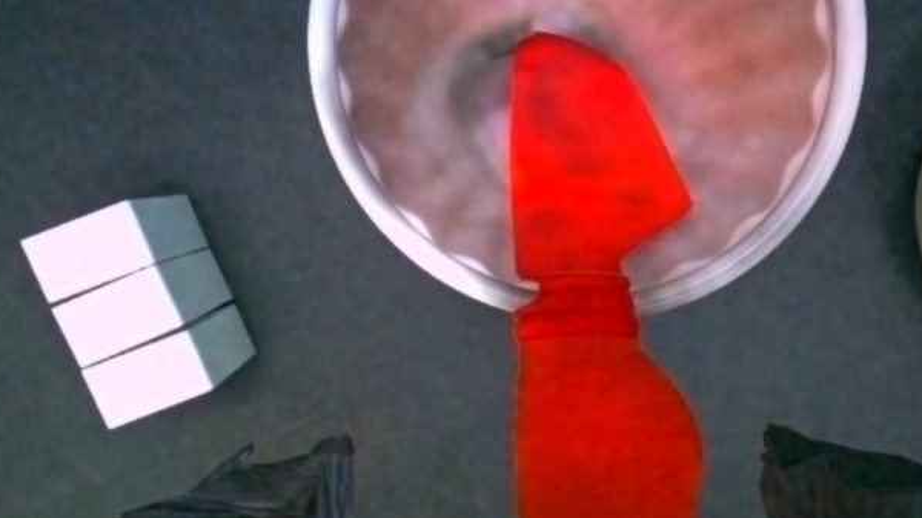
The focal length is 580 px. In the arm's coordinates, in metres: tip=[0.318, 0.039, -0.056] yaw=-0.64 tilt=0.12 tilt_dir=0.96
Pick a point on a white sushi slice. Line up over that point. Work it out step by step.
White sushi slice: pixel (108, 334)
Going straight down, the gripper lands at: (546, 426)
Gap right in the picture ≈ -0.131 m
Gap up in the picture ≈ -0.010 m (measured parallel to the ground, though from here the point appears above the landing spot)
Picture right, in the arm's axes = (cos(yaw), sin(yaw)) = (cos(-0.64), sin(-0.64)) = (0.802, -0.597)
Picture up, in the arm's axes = (-sin(yaw), cos(yaw)) = (0.597, 0.802)
Move = gap right × picture right + gap up × picture up = -0.131 × (0.802, -0.597) + (-0.010) × (0.597, 0.802) = (-0.111, 0.070) m
New position = tip + move = (0.318, 0.039) + (-0.111, 0.070) = (0.207, 0.109) m
Length of the move = √((-0.111)² + 0.070²) = 0.131 m
Lined up to begin with (within 0.02 m)? 0.131 ≥ 0.02, so no
